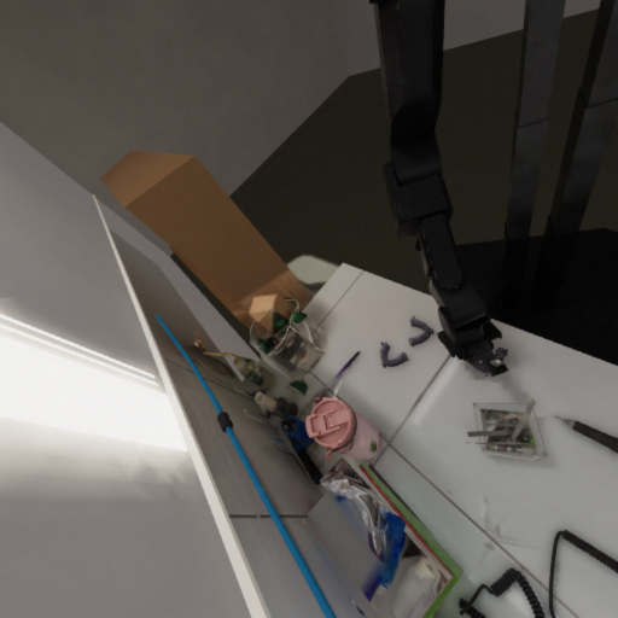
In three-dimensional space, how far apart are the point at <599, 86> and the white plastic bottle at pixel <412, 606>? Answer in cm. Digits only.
83.8
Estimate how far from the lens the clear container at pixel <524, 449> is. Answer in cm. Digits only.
50.8
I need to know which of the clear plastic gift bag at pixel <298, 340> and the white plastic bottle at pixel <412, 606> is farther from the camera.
clear plastic gift bag
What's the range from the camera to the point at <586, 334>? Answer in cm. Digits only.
82.8
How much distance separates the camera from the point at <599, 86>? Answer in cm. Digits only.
44.1
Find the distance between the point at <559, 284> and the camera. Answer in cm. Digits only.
81.0
